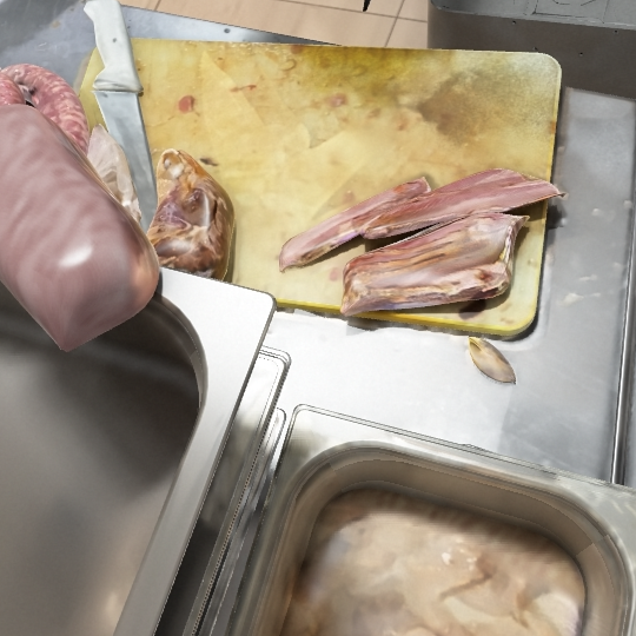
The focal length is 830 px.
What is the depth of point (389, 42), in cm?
183.7
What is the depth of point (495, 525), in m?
0.649
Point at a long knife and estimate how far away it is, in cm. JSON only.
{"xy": [119, 108], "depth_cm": 86.7}
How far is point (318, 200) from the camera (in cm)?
79.0
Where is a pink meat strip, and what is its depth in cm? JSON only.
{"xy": [478, 197], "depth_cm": 73.4}
